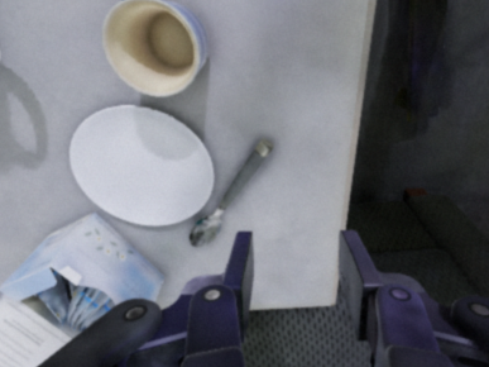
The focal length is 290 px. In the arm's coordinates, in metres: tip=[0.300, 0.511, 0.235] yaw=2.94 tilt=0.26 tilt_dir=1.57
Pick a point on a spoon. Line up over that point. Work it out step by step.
Spoon: pixel (252, 165)
Spot straight below the gripper: (276, 111)
Gap right in the image ≈ -0.027 m
Gap up in the image ≈ -0.052 m
Image right, in the arm's axes = (cos(yaw), sin(yaw)) = (cos(2.94), sin(2.94)) = (-0.980, 0.200)
Image up, in the arm's axes = (-sin(yaw), cos(yaw)) = (-0.200, -0.980)
Move = gap right * image right + gap up * image up = -0.027 * (-0.980, 0.200) + (-0.052) * (-0.200, -0.980) = (0.037, 0.046) m
Goal = tip + move = (0.300, 0.511) + (0.037, 0.046) = (0.337, 0.557) m
Distance to move = sqrt(0.037^2 + 0.046^2) = 0.059 m
Already lined up (within 0.02 m)? 0.059 >= 0.02, so no
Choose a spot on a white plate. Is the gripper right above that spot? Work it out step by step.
White plate: pixel (130, 157)
Spot straight below the gripper: (276, 111)
Gap right in the image ≈ -0.150 m
Gap up in the image ≈ -0.044 m
Image right, in the arm's axes = (cos(yaw), sin(yaw)) = (cos(2.94), sin(2.94)) = (-0.980, 0.200)
Image up, in the arm's axes = (-sin(yaw), cos(yaw)) = (-0.200, -0.980)
Move = gap right * image right + gap up * image up = -0.150 * (-0.980, 0.200) + (-0.044) * (-0.200, -0.980) = (0.156, 0.013) m
Goal = tip + move = (0.300, 0.511) + (0.156, 0.013) = (0.456, 0.524) m
Distance to move = sqrt(0.156^2 + 0.013^2) = 0.157 m
Lined up (within 0.02 m)? 0.157 >= 0.02, so no
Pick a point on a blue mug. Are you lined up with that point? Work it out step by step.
Blue mug: pixel (154, 29)
Spot straight below the gripper: (276, 111)
Gap right in the image ≈ -0.101 m
Gap up in the image ≈ 0.075 m
Image right, in the arm's axes = (cos(yaw), sin(yaw)) = (cos(2.94), sin(2.94)) = (-0.980, 0.200)
Image up, in the arm's axes = (-sin(yaw), cos(yaw)) = (-0.200, -0.980)
Move = gap right * image right + gap up * image up = -0.101 * (-0.980, 0.200) + 0.075 * (-0.200, -0.980) = (0.084, -0.094) m
Goal = tip + move = (0.300, 0.511) + (0.084, -0.094) = (0.384, 0.417) m
Distance to move = sqrt(0.084^2 + (-0.094)^2) = 0.126 m
Lined up (within 0.02 m)? 0.126 >= 0.02, so no
